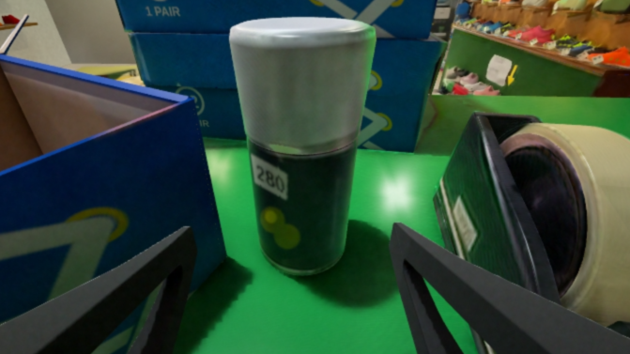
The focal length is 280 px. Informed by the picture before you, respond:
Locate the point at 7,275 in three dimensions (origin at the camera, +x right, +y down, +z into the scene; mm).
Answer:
(-98, 31, 85)

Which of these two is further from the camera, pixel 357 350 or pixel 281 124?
pixel 357 350

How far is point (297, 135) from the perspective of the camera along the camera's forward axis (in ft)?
0.419

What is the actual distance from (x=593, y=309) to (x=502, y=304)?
92 mm

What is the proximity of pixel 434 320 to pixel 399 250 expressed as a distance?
0.080ft

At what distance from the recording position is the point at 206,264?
17.8 centimetres

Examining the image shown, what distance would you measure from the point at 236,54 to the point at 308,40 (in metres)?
0.036

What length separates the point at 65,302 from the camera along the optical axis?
0.059m

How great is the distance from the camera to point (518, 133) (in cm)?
15.8

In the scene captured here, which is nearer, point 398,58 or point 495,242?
point 495,242

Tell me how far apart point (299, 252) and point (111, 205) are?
10.3 centimetres

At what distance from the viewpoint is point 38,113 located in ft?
0.673

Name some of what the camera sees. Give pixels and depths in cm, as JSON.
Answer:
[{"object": "spray can", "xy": [282, 193], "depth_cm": 15.0}]

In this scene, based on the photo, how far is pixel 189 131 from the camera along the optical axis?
0.135 meters

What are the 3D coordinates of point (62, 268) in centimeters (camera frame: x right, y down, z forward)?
(-9.3, 3.3, 9.9)

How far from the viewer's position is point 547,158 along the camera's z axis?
0.445 feet

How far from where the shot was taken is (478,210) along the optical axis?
172 millimetres

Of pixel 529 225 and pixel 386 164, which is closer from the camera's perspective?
pixel 529 225
